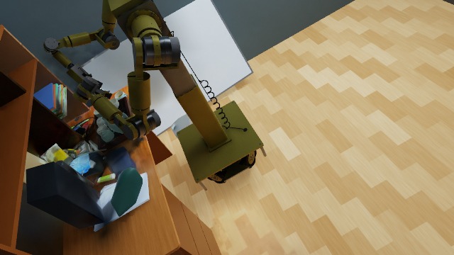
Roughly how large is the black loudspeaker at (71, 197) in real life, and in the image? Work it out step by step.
Actual size: about 36.1 cm
Endpoints: (26, 175), (103, 214)
Apparent size = sqrt((103 - 26)^2 + (214 - 175)^2) = 86 px
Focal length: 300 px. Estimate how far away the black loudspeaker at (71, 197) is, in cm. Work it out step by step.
Depth = focal length * actual size / apparent size = 300 * 36.1 / 86 = 125.9 cm
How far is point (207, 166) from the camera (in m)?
1.98
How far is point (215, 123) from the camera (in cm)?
190.6
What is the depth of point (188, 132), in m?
2.23
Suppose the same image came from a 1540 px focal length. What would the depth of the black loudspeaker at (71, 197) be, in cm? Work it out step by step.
Depth = focal length * actual size / apparent size = 1540 * 36.1 / 86 = 646.4 cm
